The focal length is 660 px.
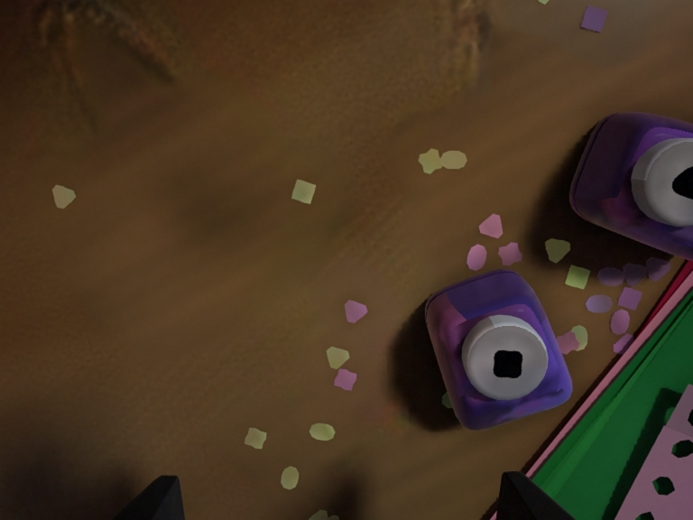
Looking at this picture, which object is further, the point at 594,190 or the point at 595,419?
the point at 595,419

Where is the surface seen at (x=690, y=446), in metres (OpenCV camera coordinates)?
(0.079, 0.043, 0.153)

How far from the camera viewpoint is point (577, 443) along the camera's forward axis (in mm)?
155

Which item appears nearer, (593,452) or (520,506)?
(520,506)

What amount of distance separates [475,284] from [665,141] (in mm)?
47

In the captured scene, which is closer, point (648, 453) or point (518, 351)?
point (518, 351)

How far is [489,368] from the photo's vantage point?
124 millimetres

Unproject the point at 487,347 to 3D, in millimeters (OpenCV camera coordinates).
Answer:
(26, 16, 123)

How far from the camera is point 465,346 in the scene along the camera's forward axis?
12.7 centimetres

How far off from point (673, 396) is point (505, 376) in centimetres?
5.3

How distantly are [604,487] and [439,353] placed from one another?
0.056 meters

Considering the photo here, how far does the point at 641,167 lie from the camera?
4.69 inches

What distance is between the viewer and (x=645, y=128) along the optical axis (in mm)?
122

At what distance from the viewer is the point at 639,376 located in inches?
5.95

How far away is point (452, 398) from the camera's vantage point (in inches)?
5.56

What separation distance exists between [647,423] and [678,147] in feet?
0.227

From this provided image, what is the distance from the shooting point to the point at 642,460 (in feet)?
0.506
